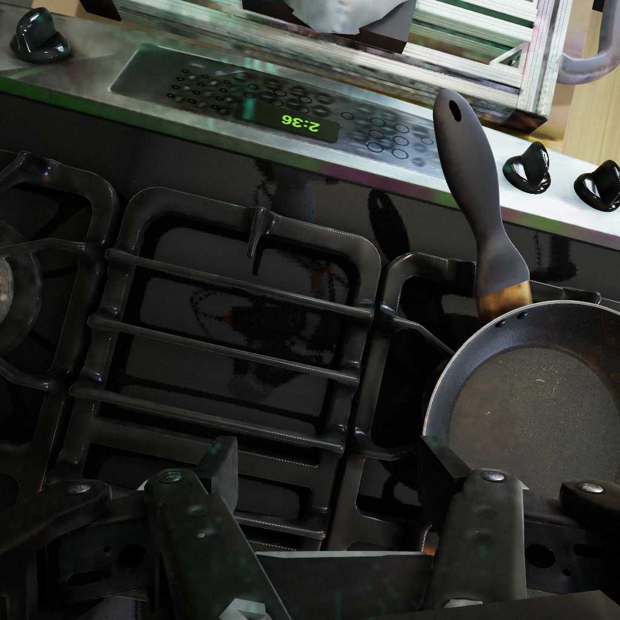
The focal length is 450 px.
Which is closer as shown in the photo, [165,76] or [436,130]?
[436,130]

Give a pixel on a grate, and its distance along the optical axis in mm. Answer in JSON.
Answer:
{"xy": [335, 436], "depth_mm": 344}

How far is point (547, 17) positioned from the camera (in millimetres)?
486

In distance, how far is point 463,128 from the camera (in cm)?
29.4

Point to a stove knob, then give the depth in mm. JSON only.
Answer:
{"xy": [37, 36], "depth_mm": 382}

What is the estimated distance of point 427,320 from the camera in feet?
1.298

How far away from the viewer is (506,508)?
0.251 feet

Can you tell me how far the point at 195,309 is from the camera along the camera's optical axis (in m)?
0.379

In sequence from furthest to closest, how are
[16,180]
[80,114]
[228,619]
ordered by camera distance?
[80,114], [16,180], [228,619]

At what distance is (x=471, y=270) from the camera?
1.137 feet

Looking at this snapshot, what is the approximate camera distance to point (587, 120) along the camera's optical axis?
1402 mm

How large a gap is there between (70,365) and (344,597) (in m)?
0.333

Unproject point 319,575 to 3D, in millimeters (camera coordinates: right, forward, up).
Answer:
(1, 70, -42)

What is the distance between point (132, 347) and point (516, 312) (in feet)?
0.983

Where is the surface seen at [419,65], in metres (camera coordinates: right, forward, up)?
(0.118, 0.483, 0.263)

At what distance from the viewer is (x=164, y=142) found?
0.384m

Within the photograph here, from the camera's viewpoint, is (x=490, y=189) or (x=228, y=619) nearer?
(x=228, y=619)

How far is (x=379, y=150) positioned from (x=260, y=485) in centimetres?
31.3

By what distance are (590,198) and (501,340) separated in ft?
0.656
